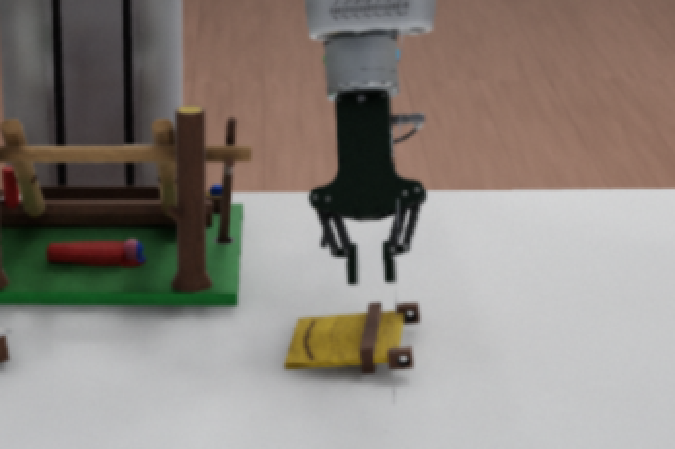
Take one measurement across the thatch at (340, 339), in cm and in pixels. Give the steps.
Physical size ≈ 8.6 cm
Opposite edges: (291, 339), (400, 339)
Size in the image = 400 - 291 = 109 px
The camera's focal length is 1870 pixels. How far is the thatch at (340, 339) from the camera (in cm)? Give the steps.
Depth = focal length × physical size / size in the image = 1870 × 8.6 / 109 = 147.5 cm
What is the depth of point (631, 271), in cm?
159.8
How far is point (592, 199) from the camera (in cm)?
177.4
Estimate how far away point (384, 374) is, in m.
1.418
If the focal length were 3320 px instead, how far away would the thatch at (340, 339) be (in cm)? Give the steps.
Depth = focal length × physical size / size in the image = 3320 × 8.6 / 109 = 261.9 cm
